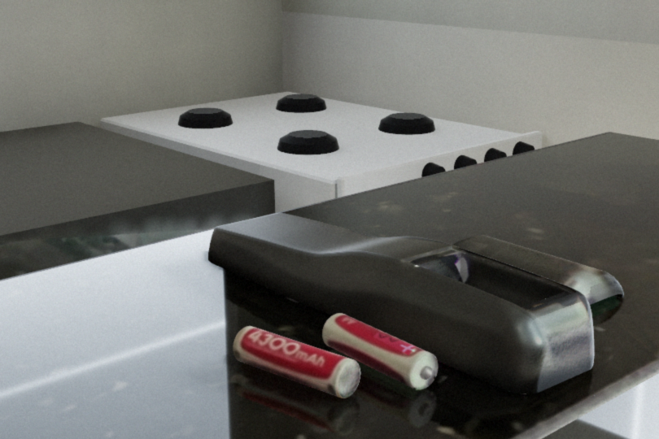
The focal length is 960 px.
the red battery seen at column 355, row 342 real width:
1.4 cm
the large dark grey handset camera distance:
34.2 cm
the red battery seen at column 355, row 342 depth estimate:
36.3 cm
